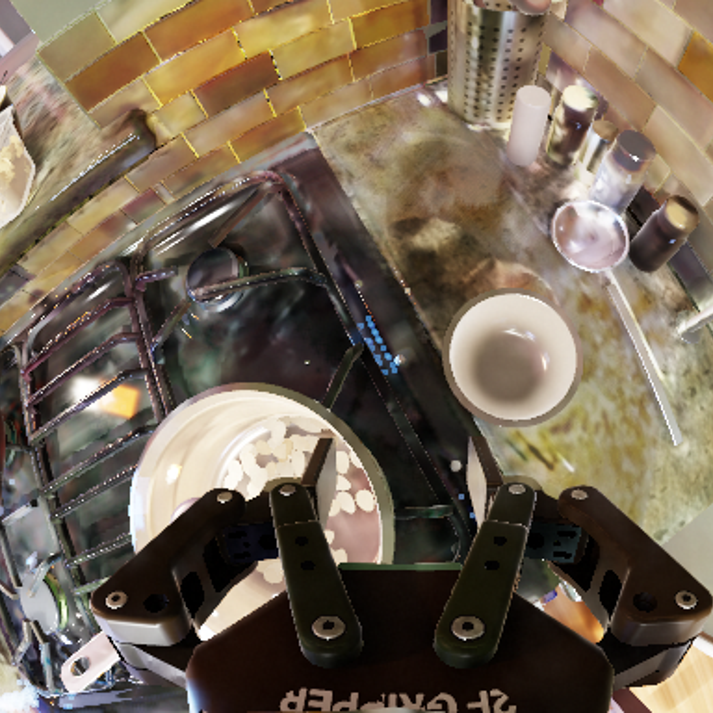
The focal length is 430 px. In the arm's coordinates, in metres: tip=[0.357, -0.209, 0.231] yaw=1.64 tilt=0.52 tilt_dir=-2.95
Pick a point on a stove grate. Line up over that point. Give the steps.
Stove grate: at (372, 364)
Spot straight below the gripper: (420, 461)
Error right in the image ≈ -0.044 m
Error up in the image ≈ 0.087 m
Image right, in the arm's axes = (cos(yaw), sin(yaw)) = (cos(1.64), sin(1.64)) = (-0.069, 0.998)
Image up, in the arm's axes = (-sin(yaw), cos(yaw)) = (-0.998, -0.069)
Move = error right * image right + error up * image up = -0.044 * (-0.069, 0.998) + 0.087 * (-0.998, -0.069) = (-0.084, -0.050) m
Goal = tip + move = (0.357, -0.209) + (-0.084, -0.050) = (0.273, -0.259) m
Distance to move = sqrt((-0.084)^2 + (-0.050)^2) = 0.098 m
Lined up to begin with (within 0.02 m)? 0.098 >= 0.02, so no
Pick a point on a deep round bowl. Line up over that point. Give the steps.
Deep round bowl: at (517, 344)
Spot straight below the gripper: (420, 461)
Error right in the image ≈ 0.095 m
Error up in the image ≈ 0.113 m
Image right, in the arm's axes = (cos(yaw), sin(yaw)) = (cos(1.64), sin(1.64)) = (-0.069, 0.998)
Image up, in the arm's axes = (-sin(yaw), cos(yaw)) = (-0.998, -0.069)
Move = error right * image right + error up * image up = 0.095 * (-0.069, 0.998) + 0.113 * (-0.998, -0.069) = (-0.119, 0.087) m
Goal = tip + move = (0.357, -0.209) + (-0.119, 0.087) = (0.238, -0.122) m
Distance to move = sqrt((-0.119)^2 + 0.087^2) = 0.147 m
Lined up to begin with (within 0.02 m)? 0.147 >= 0.02, so no
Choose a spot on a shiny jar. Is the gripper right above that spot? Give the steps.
Shiny jar: at (574, 132)
Spot straight below the gripper: (420, 461)
Error right in the image ≈ 0.178 m
Error up in the image ≈ 0.344 m
Image right, in the arm's axes = (cos(yaw), sin(yaw)) = (cos(1.64), sin(1.64)) = (-0.069, 0.998)
Image up, in the arm's axes = (-sin(yaw), cos(yaw)) = (-0.998, -0.069)
Move = error right * image right + error up * image up = 0.178 * (-0.069, 0.998) + 0.344 * (-0.998, -0.069) = (-0.356, 0.154) m
Goal = tip + move = (0.357, -0.209) + (-0.356, 0.154) = (0.001, -0.055) m
Distance to move = sqrt((-0.356)^2 + 0.154^2) = 0.388 m
Lined up (within 0.02 m)? 0.388 >= 0.02, so no
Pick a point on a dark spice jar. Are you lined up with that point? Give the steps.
Dark spice jar: at (684, 218)
Spot straight below the gripper: (420, 461)
Error right in the image ≈ 0.258 m
Error up in the image ≈ 0.210 m
Image right, in the arm's axes = (cos(yaw), sin(yaw)) = (cos(1.64), sin(1.64)) = (-0.069, 0.998)
Image up, in the arm's axes = (-sin(yaw), cos(yaw)) = (-0.998, -0.069)
Move = error right * image right + error up * image up = 0.258 * (-0.069, 0.998) + 0.210 * (-0.998, -0.069) = (-0.227, 0.243) m
Goal = tip + move = (0.357, -0.209) + (-0.227, 0.243) = (0.130, 0.034) m
Distance to move = sqrt((-0.227)^2 + 0.243^2) = 0.333 m
Lined up (within 0.02 m)? 0.333 >= 0.02, so no
